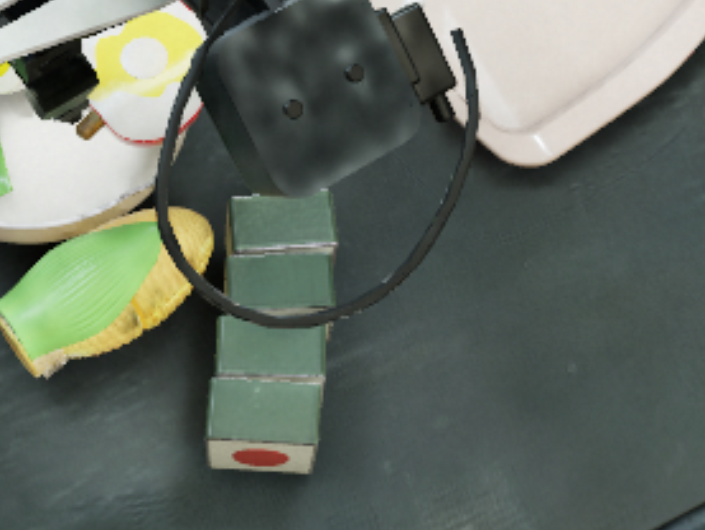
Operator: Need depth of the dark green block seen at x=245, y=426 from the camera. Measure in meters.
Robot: 0.603 meters
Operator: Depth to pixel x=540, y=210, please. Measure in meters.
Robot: 0.685 meters
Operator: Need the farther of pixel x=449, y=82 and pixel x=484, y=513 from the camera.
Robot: pixel x=484, y=513
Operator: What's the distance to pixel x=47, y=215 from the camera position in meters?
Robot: 0.663 meters
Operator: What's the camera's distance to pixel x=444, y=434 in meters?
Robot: 0.646 meters
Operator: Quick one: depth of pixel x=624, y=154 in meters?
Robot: 0.697 meters
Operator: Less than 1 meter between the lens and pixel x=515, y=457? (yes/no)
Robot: yes
